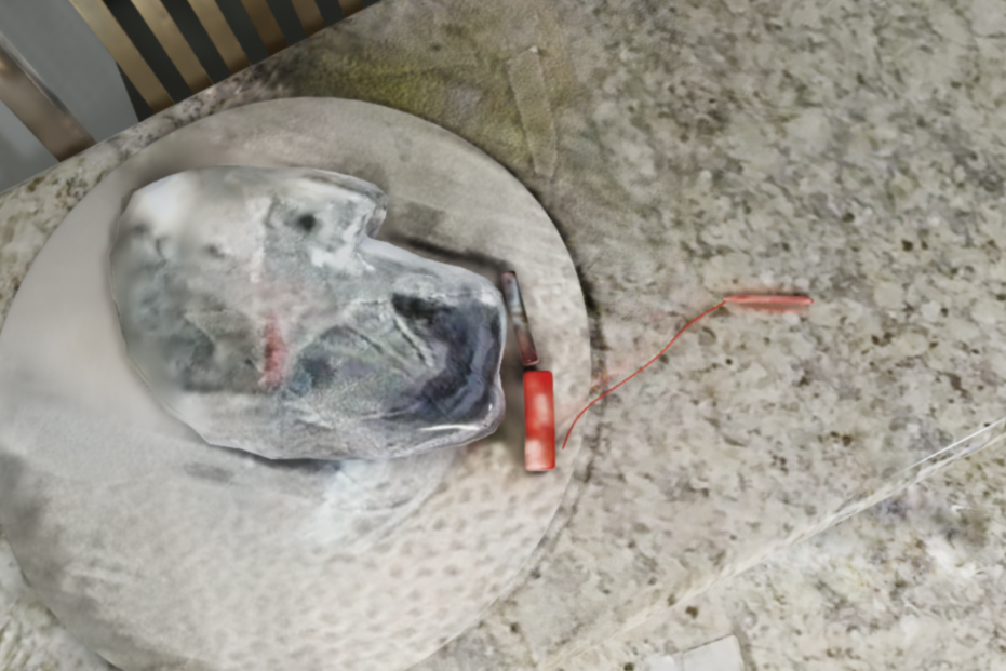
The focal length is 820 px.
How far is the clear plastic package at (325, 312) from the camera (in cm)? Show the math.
Real span ≈ 26.9 cm
Opposite edges: (116, 309), (506, 316)
Apparent span = √((506 - 116)² + (316 - 309)²) = 390 px
Distance from the camera = focal length × real span / apparent span = 820 × 26.9 / 390 = 56.6 cm
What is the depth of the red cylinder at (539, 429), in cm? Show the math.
Real span ≈ 6.3 cm
Opposite edges: (538, 370), (541, 471)
Apparent span = √((541 - 538)² + (471 - 370)²) = 101 px
Distance from the camera = focal length × real span / apparent span = 820 × 6.3 / 101 = 51.1 cm
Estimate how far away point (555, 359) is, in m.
0.537
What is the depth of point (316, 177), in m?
0.570
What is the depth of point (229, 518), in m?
0.536
